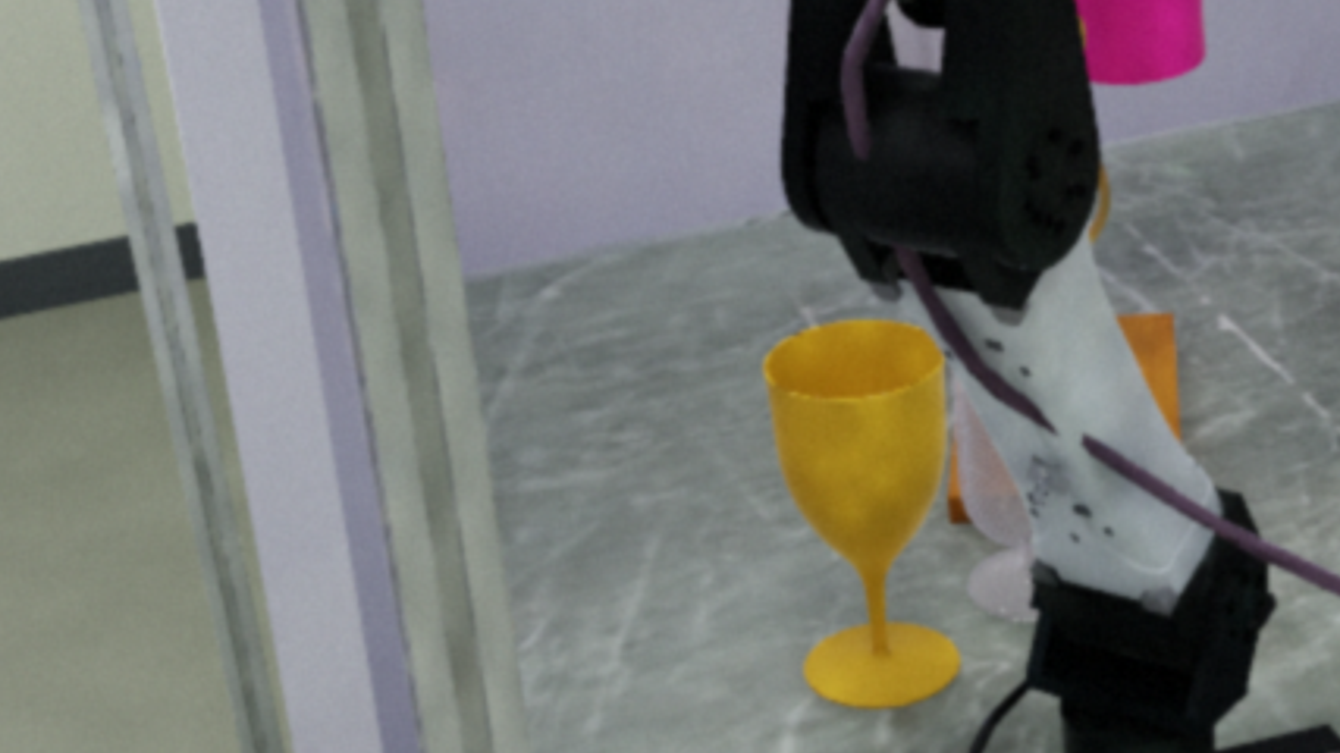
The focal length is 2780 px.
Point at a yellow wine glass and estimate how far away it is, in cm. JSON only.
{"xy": [883, 469], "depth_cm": 124.8}
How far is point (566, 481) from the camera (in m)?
1.552
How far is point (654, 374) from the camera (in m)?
1.658
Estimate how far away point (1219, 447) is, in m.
1.494
